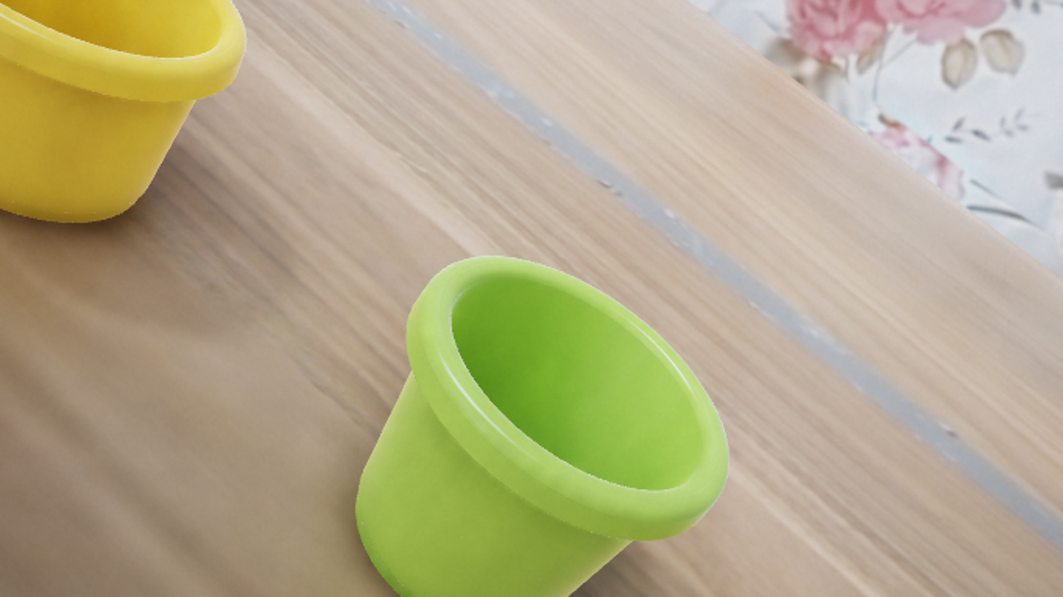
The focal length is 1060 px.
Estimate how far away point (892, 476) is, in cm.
25.1
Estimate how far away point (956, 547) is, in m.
0.240
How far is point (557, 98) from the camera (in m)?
0.329
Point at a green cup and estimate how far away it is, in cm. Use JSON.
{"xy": [477, 480], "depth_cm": 13.3}
